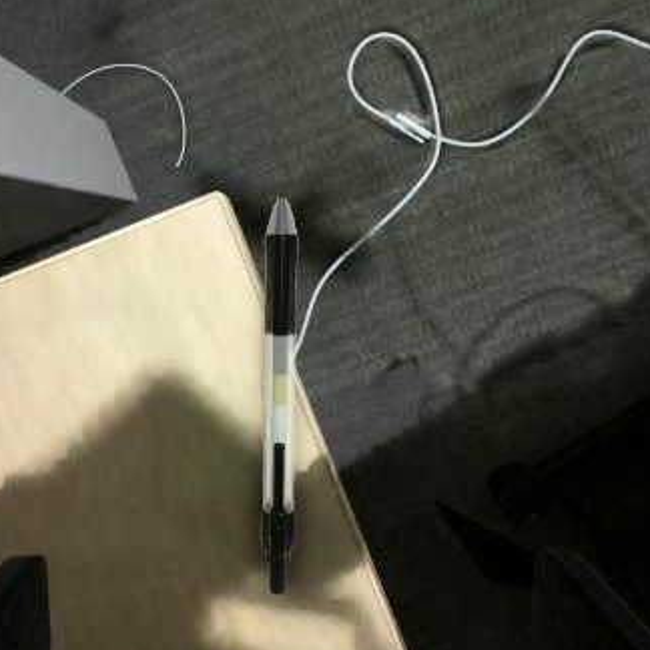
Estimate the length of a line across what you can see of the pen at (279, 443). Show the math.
Real size ≈ 14.3 cm
Edges: (278, 593), (281, 192)
Size in pixels = √((281 - 278)² + (593 - 192)²) = 401 px
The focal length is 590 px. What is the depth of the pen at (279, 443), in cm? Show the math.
Depth = focal length × real size / size in pixels = 590 × 14.3 / 401 = 21.0 cm
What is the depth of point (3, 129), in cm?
51.0
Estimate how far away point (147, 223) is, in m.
0.205
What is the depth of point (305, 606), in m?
0.226
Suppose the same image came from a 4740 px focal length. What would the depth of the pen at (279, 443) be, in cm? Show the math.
Depth = focal length × real size / size in pixels = 4740 × 14.3 / 401 = 169.0 cm
